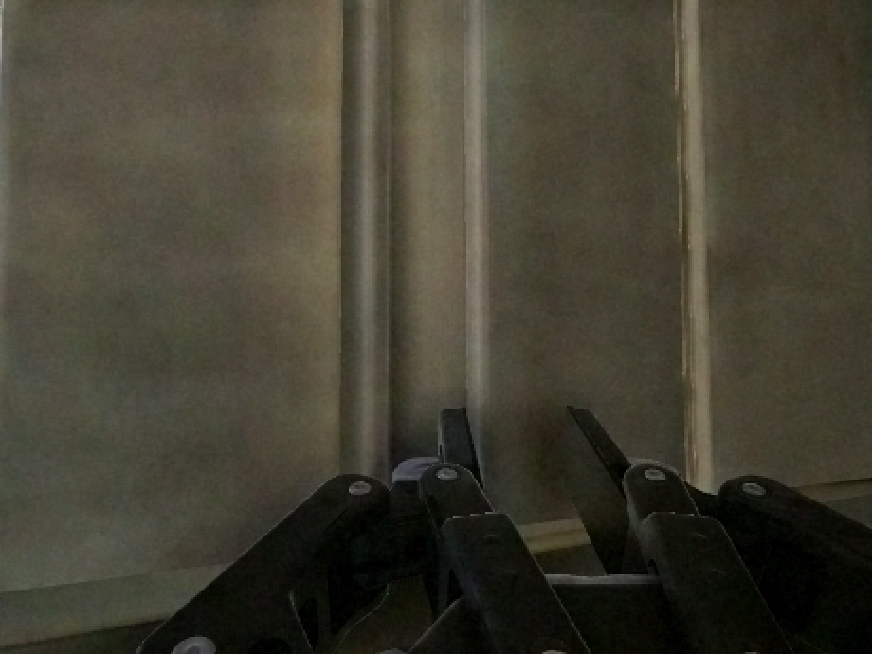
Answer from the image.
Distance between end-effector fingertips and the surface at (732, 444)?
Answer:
0.160 m
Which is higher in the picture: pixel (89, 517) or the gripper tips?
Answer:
The gripper tips
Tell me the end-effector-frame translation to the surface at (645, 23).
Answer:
Right: 0.062 m; up: 0.123 m; forward: 0.112 m
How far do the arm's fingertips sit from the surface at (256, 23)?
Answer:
0.124 m
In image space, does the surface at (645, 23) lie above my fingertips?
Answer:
Yes
